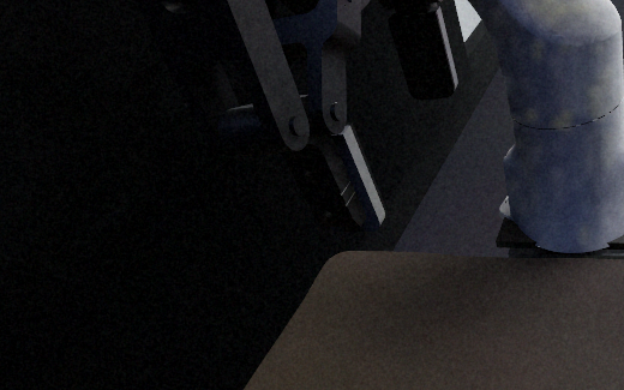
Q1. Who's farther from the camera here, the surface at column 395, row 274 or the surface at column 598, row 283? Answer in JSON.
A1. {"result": "surface at column 395, row 274"}

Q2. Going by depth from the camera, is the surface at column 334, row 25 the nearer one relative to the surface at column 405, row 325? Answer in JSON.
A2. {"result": true}

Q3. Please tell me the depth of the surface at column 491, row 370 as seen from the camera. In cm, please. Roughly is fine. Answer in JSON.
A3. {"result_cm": 43}

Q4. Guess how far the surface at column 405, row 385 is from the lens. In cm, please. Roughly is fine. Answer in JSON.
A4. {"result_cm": 46}

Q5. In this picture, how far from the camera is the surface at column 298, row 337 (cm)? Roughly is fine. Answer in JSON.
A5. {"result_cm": 58}

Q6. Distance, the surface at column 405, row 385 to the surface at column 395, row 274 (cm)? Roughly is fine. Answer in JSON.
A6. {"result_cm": 16}

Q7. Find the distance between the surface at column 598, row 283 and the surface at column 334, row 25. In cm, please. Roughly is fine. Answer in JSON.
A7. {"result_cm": 43}

